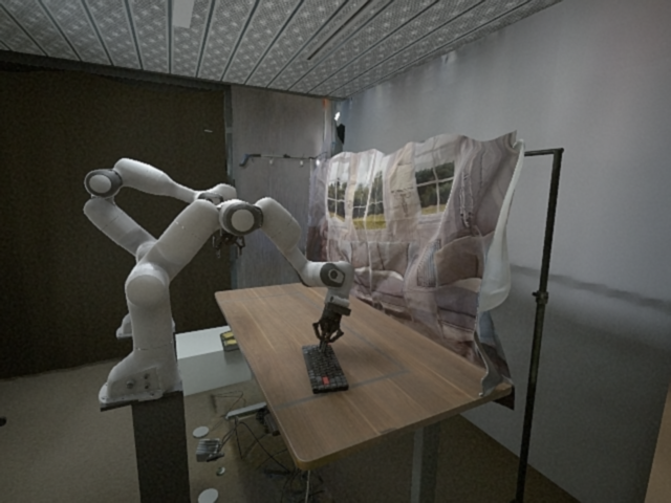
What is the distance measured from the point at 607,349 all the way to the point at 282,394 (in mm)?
1490

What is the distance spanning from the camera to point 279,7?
1.780 meters

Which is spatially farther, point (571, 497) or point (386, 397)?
point (571, 497)

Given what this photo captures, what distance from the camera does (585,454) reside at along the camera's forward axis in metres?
1.655

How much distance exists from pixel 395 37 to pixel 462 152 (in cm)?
124.6

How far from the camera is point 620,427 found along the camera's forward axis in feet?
5.010

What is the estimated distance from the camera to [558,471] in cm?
177.1

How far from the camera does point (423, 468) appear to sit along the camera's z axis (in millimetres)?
1027

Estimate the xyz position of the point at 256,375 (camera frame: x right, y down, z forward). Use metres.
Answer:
(-0.266, 0.418, 1.154)

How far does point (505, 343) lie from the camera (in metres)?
2.013

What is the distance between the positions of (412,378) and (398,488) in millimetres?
981

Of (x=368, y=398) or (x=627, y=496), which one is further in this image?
(x=627, y=496)

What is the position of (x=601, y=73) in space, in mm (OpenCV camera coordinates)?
(1198, -801, 1546)

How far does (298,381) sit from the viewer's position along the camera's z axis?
111.9 cm

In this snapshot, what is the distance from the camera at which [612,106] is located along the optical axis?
151.2 centimetres

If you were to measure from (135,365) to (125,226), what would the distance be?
0.617m

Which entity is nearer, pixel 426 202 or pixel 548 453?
pixel 426 202
